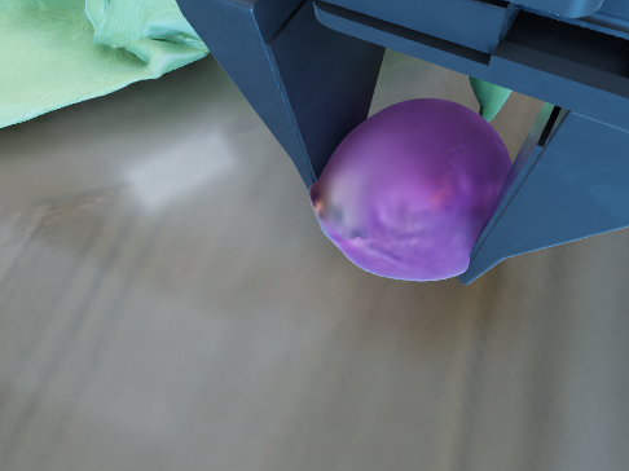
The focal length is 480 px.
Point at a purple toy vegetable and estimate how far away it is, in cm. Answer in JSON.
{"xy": [397, 192], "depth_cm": 10.7}
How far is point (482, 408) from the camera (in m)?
0.152
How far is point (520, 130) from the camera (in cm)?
19.4
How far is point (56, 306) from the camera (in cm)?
17.7
